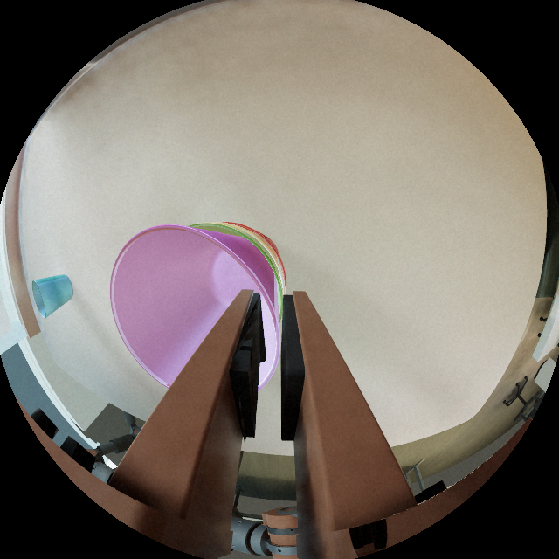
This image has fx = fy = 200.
1. Along the viewing direction, how far away is the point at [465, 235]?
about 17.0 centimeters
2. What's the range from the camera to the blue plastic cup located at [58, 288]?
about 20.4 centimeters
3. depth from camera for the point at [328, 142]
about 16.2 centimeters
4. What depth would a depth sensor at the camera report for the point at [243, 179]?
about 18.0 centimeters
5. Is the point at [497, 287] nearer to the point the photo was taken from than the point at [373, 81]?
no
6. What's the camera depth reading for the point at [122, 217]?
about 19.9 centimeters
